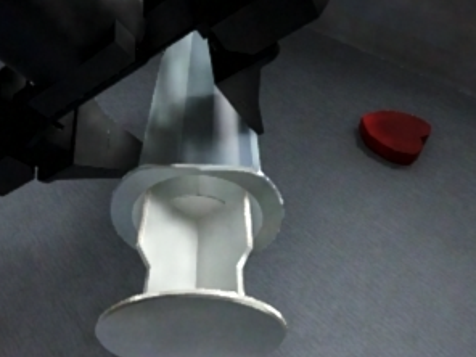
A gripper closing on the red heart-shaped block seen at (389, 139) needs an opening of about 0.060 meters.
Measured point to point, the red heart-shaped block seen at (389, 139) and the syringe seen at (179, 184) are 0.218 meters apart.
